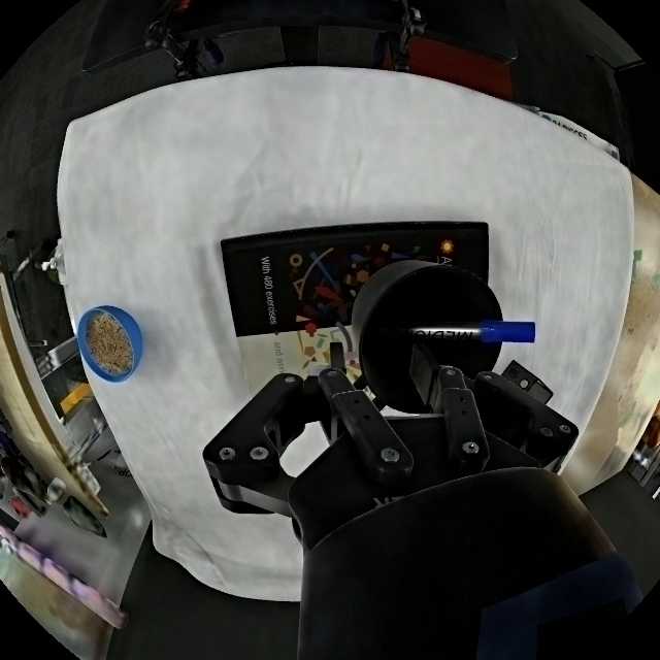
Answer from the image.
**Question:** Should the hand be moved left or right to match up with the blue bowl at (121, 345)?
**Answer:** left

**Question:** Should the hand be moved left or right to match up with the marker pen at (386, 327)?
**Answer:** right

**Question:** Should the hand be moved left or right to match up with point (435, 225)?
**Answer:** right

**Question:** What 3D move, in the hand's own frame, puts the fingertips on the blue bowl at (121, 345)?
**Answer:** 0.282 m to the left, then 0.042 m down, then 0.102 m forward

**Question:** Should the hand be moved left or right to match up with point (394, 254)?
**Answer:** right

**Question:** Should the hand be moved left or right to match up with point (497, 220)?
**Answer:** right

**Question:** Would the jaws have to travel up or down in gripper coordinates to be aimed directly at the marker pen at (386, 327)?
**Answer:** down

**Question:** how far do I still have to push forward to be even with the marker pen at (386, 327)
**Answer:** around 0.084 m

